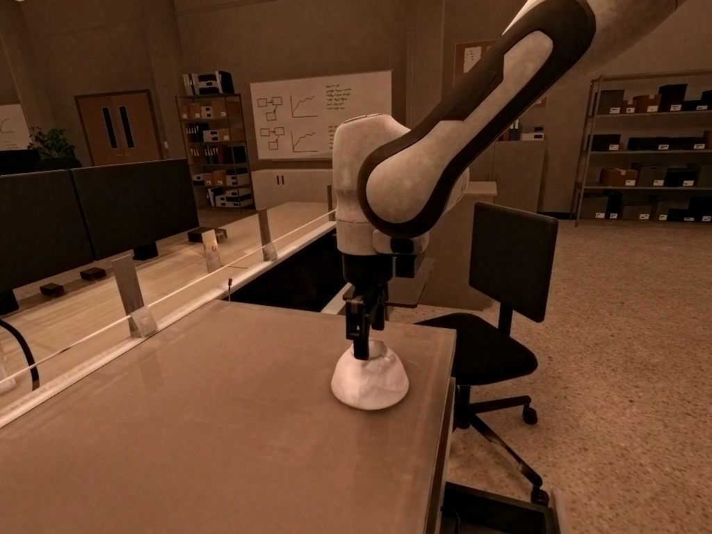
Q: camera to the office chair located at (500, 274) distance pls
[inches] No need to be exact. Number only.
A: 57
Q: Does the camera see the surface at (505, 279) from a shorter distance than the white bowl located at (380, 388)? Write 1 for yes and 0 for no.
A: 0
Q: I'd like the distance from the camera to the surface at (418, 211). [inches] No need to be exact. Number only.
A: 14
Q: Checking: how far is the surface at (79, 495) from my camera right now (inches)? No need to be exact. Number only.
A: 18
